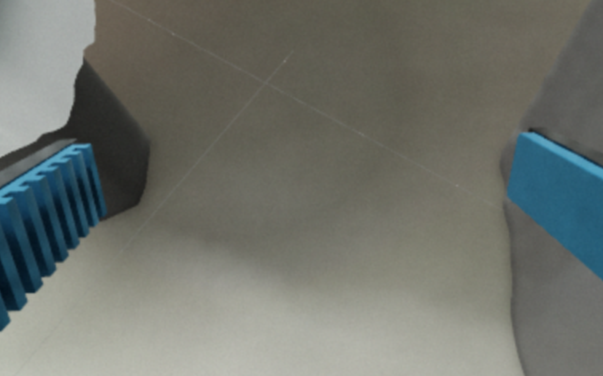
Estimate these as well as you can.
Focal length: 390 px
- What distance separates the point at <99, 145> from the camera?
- about 56.9cm
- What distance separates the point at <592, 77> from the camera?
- about 39.9cm
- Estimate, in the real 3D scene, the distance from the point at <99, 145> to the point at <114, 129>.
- about 5.2cm
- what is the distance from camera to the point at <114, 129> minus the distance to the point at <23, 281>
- about 54.8cm
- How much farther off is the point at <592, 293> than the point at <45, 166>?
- about 30.7cm
